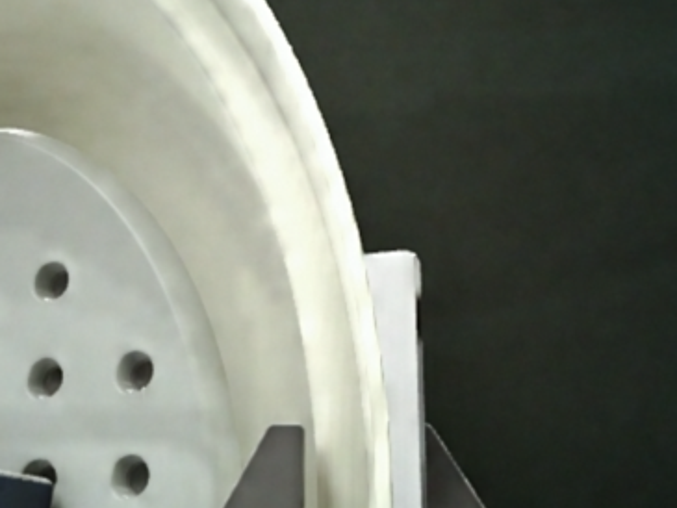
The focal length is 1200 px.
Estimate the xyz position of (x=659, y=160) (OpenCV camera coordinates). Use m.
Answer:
(0.051, -0.015, 0.190)

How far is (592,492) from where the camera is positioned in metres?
0.18

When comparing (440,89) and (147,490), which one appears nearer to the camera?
(147,490)

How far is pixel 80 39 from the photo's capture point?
0.647ft

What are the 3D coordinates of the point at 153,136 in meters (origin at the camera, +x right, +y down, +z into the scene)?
(-0.030, -0.019, 0.195)

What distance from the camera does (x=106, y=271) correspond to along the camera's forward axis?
7.38 inches

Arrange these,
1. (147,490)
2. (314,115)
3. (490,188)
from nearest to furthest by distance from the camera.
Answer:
(314,115) < (147,490) < (490,188)

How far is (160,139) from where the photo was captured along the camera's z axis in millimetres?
194

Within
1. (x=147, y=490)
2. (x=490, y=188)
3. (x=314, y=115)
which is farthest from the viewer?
(x=490, y=188)

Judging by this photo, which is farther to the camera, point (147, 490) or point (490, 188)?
point (490, 188)

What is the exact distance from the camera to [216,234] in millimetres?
188

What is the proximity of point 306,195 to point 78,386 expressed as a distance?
62 mm

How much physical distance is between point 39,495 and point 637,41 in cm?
11.8

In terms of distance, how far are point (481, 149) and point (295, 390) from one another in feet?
0.18

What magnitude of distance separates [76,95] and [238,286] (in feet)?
0.15

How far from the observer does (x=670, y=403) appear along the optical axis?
180mm

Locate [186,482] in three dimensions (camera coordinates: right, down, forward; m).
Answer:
(-0.022, 0.033, 0.173)

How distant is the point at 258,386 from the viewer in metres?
0.18

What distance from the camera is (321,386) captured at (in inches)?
5.26

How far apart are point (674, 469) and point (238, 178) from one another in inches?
3.06

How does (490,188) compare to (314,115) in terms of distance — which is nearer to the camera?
(314,115)

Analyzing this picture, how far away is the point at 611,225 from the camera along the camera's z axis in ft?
0.62

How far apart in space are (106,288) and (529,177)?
0.232 feet
